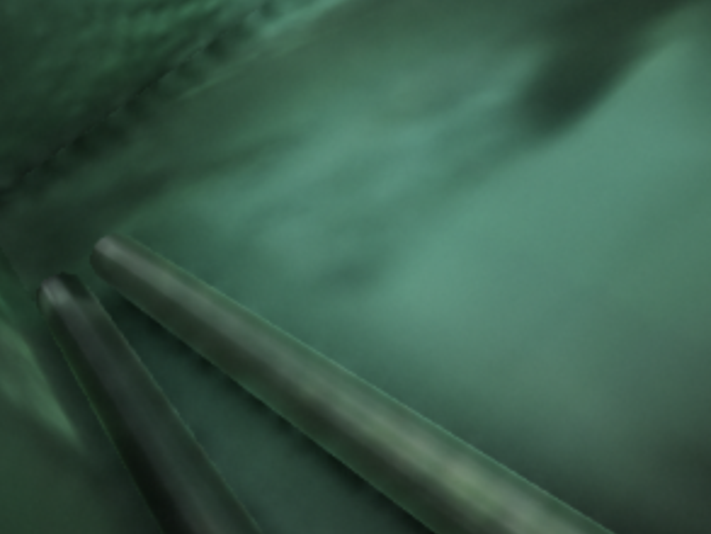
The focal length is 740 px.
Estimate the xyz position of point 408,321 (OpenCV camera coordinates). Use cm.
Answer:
(0.5, 0.5, 7.0)

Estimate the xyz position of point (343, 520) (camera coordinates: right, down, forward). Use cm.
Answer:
(-0.1, 2.0, 5.7)

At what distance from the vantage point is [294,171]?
9.9 cm

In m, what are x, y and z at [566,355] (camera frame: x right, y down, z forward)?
(0.017, 0.007, 0.059)

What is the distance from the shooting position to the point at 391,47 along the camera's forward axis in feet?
0.37

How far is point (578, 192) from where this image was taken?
73mm

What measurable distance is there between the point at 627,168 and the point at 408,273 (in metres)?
0.02

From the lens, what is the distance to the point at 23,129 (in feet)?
0.43

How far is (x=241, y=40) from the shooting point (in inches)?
5.63

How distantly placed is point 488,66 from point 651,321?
0.05 meters

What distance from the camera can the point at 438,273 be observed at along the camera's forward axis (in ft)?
0.24

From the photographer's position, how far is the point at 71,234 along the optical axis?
113mm

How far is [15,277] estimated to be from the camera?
0.10 metres

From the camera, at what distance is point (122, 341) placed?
77 millimetres

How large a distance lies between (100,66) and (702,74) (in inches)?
4.01
